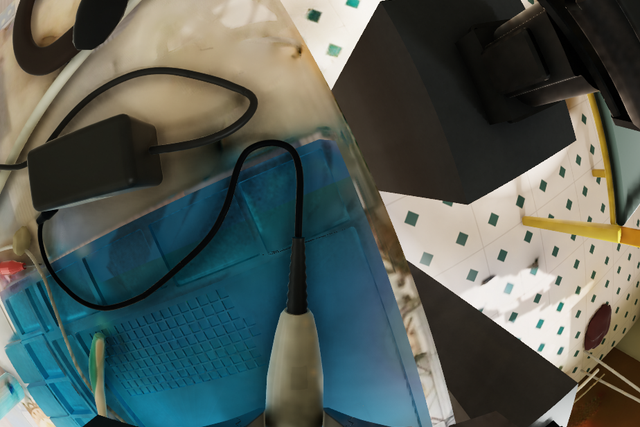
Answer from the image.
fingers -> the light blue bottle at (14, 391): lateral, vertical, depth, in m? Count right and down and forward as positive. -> [-0.281, 0.053, 0.009]
